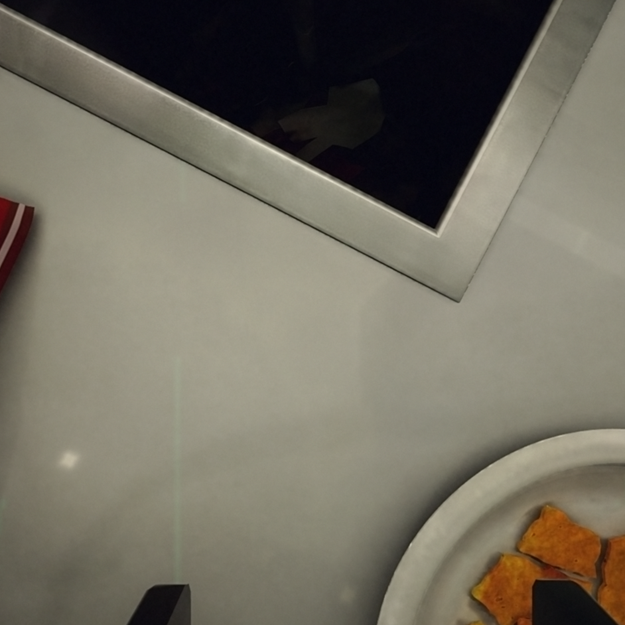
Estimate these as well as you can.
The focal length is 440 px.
Distance of point (x=50, y=589) from the lens?
A: 14.5cm B: 7.1cm
A
In three-dimensional space, how far apart are point (x=501, y=277) and point (x=50, y=589)?
A: 18.4cm B: 11.1cm
A
Determine the distance from point (x=0, y=364) to point (x=576, y=219).
A: 10.0cm B: 19.9cm
B
From where this photo was taken, how far away is point (x=139, y=232)?
A: 14.5cm B: 25.8cm C: 8.2cm
A
Point (x=0, y=364) is how far from the camera?
A: 14.4cm B: 7.8cm
A
Is point (x=576, y=219) more than 28cm from where the picture was taken?
A: No B: Yes
A
